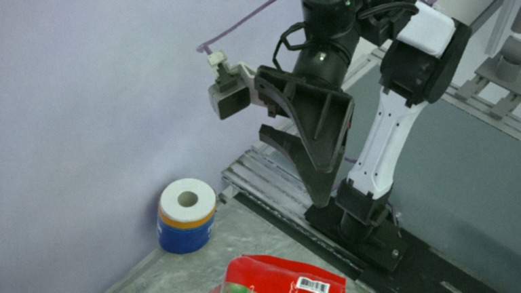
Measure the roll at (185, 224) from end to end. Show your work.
Real size ≈ 13.8 cm
Edge pixels: (184, 254), (188, 178)
Size in pixels = √((188 - 184)² + (254 - 178)²) = 76 px
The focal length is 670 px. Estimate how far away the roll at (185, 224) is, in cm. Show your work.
Distance from the camera = focal length · real size / size in pixels = 670 · 13.8 / 76 = 121.7 cm
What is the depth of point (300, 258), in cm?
123.9
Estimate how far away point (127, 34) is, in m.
0.957
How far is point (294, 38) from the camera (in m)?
1.330
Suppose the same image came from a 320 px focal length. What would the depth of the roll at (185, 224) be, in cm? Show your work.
Distance from the camera = focal length · real size / size in pixels = 320 · 13.8 / 76 = 58.1 cm
